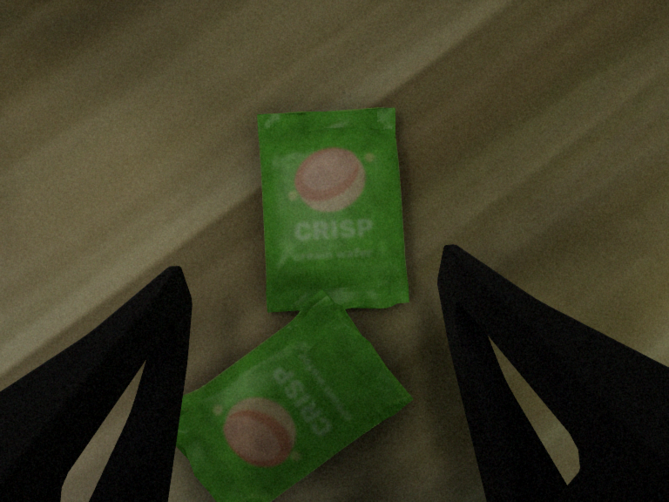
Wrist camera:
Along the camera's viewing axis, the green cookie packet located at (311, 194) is 15 centimeters out.
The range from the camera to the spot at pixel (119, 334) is 8 centimeters.
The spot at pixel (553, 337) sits 7 centimeters from the camera.
